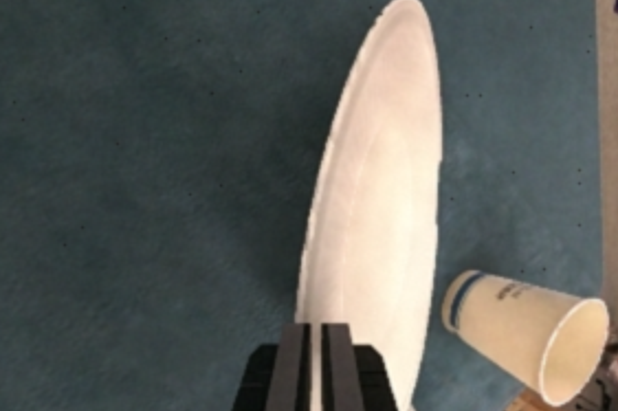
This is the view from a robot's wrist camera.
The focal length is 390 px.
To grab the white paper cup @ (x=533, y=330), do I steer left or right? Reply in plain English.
Easy: right.
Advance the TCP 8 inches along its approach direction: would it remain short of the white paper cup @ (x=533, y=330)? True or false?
false
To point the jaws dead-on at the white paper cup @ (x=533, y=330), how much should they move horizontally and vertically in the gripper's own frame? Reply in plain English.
It's 5.1 inches right and 2.6 inches down.
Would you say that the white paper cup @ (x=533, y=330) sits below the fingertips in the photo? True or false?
False.
